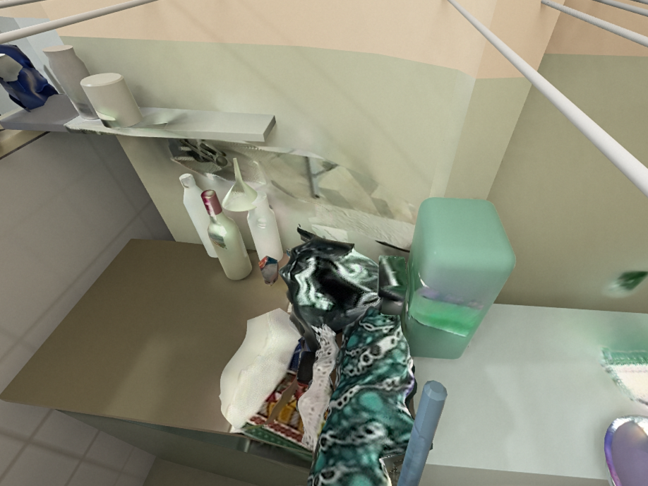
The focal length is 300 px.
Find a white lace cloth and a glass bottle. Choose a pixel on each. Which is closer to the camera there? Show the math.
White lace cloth: pixel (322, 380), depth ≈ 64.2 cm
Glass bottle: pixel (219, 236), depth ≈ 82.3 cm
Compare the depths: 64.2 < 82.3
Closer: white lace cloth
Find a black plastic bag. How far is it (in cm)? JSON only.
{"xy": [336, 302], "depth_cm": 70.9}
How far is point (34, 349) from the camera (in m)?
0.813
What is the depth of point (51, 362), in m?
0.771
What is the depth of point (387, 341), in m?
0.617
